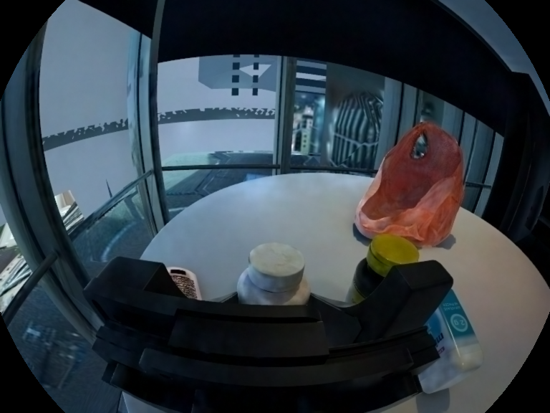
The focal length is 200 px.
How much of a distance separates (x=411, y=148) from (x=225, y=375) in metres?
0.473

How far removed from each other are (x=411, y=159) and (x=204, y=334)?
1.593 ft

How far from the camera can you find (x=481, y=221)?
39.6 cm

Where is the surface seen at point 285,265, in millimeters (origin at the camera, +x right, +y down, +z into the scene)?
(7, 38, 127)

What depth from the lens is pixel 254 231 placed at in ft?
1.129

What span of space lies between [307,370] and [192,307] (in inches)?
0.96

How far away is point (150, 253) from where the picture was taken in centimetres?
26.7

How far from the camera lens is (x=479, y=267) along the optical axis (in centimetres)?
23.0

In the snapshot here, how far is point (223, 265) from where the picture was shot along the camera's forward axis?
26.2 centimetres

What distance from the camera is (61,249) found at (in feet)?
1.229

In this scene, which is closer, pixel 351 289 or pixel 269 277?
pixel 269 277

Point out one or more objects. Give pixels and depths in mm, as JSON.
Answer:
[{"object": "pinkish-red plastic bag", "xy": [414, 192], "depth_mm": 436}]

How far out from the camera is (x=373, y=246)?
5.12 inches

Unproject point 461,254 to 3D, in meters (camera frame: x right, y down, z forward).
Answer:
(0.365, 0.095, 0.270)

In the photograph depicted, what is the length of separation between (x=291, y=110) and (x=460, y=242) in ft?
3.550

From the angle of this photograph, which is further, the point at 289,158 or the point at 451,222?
the point at 289,158

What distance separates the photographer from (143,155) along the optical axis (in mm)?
1198

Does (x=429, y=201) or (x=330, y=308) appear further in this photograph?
(x=429, y=201)
